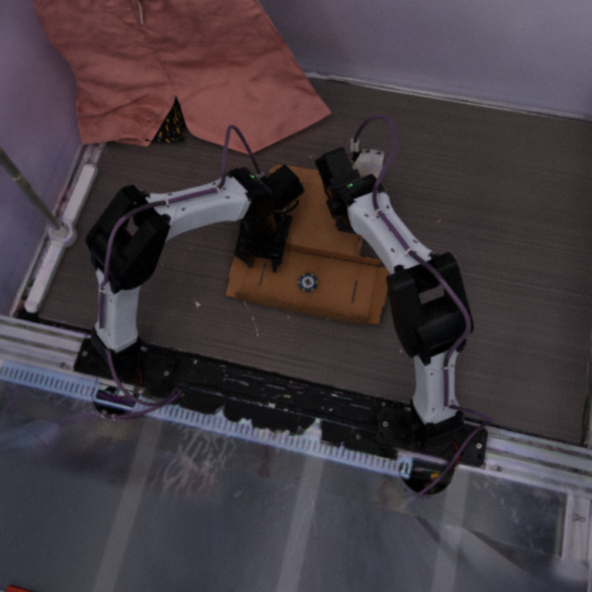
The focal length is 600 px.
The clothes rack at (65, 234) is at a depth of 130 cm.
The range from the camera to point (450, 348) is 82 cm.
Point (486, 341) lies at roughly 119 cm from the camera.
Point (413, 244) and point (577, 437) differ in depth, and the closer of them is point (413, 244).
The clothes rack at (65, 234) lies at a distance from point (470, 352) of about 88 cm.
